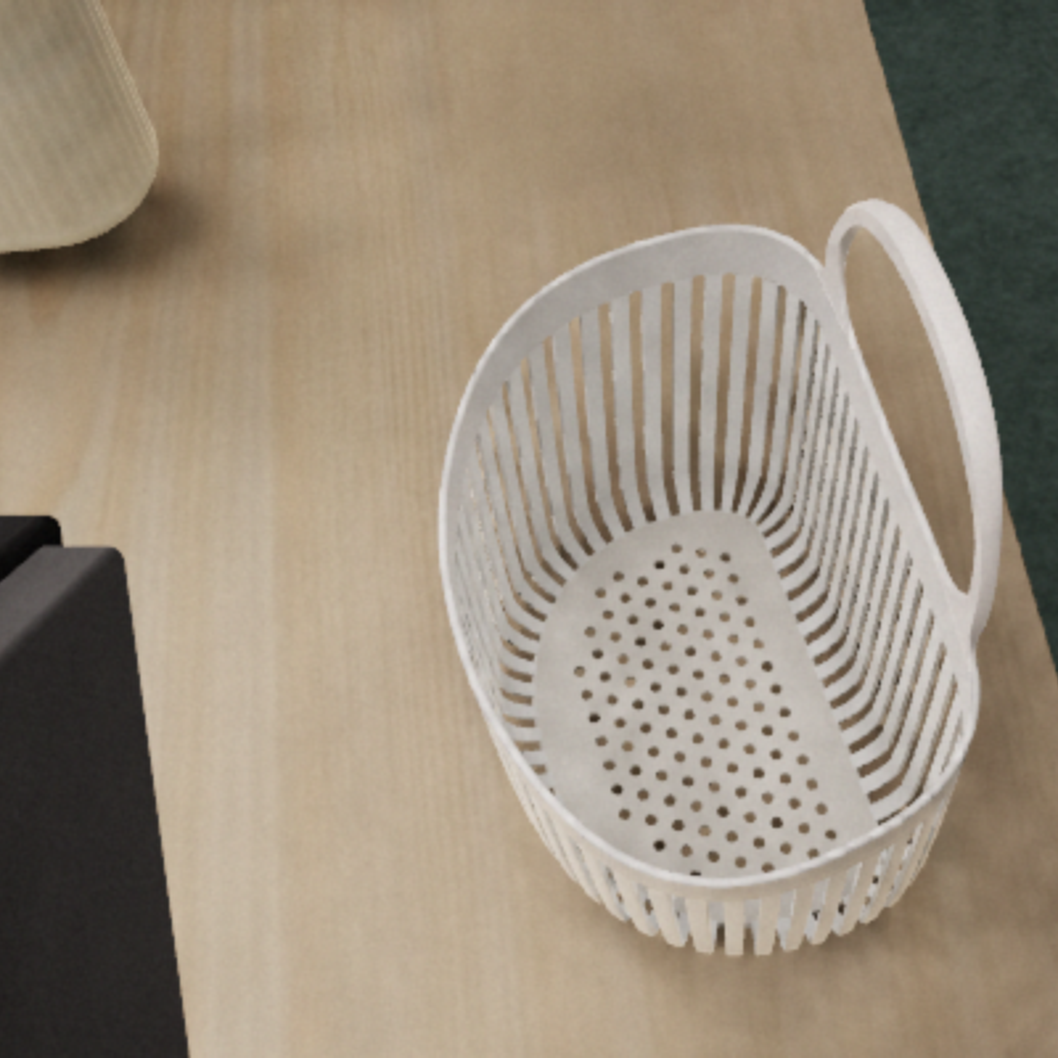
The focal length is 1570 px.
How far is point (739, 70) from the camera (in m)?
0.490
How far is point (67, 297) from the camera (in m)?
0.452
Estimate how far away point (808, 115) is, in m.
0.480
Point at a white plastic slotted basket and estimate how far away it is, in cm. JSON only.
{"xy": [569, 744], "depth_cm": 37.8}
